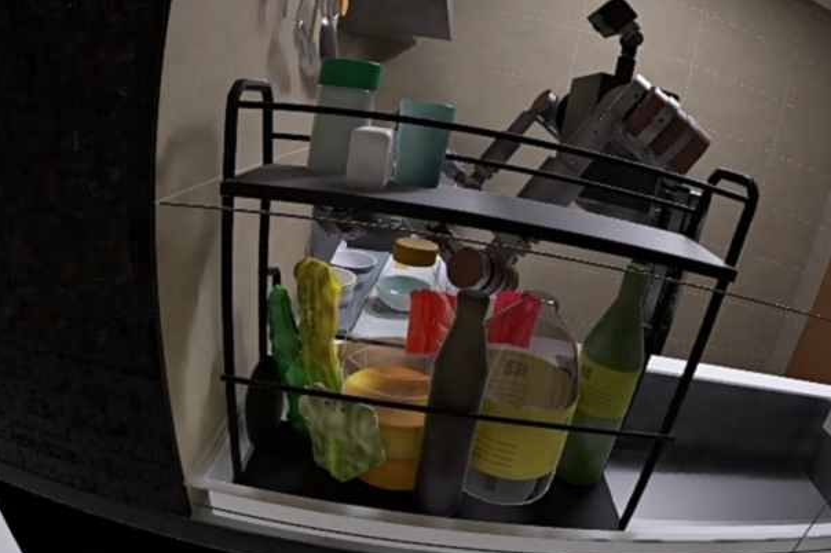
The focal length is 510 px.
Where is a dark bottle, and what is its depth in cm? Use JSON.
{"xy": [451, 372], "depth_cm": 43.2}
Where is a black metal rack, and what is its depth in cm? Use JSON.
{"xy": [286, 187], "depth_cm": 35.0}
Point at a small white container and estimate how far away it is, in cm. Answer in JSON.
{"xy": [374, 161], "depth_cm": 36.8}
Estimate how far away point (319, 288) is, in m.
0.488
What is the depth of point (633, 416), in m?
1.048
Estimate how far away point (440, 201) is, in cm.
38.5
